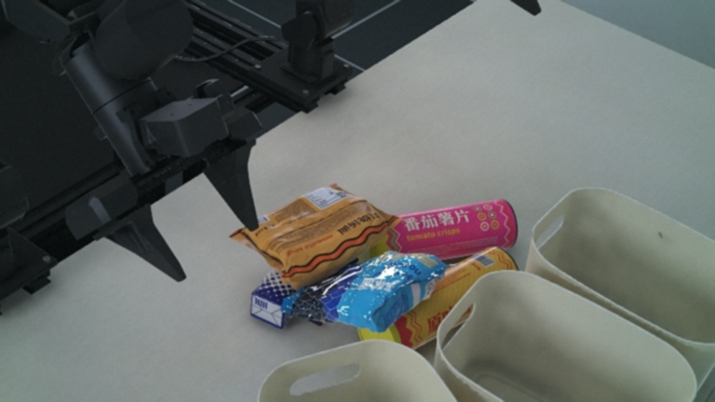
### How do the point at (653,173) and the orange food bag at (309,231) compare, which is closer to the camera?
orange food bag at (309,231)

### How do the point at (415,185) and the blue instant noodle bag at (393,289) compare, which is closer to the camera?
blue instant noodle bag at (393,289)

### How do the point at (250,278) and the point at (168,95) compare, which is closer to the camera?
point at (168,95)

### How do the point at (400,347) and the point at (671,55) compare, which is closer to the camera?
point at (400,347)

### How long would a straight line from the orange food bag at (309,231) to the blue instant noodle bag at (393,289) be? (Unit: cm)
14.9

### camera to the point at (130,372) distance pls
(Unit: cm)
111.8

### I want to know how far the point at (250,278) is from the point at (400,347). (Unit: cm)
30.9

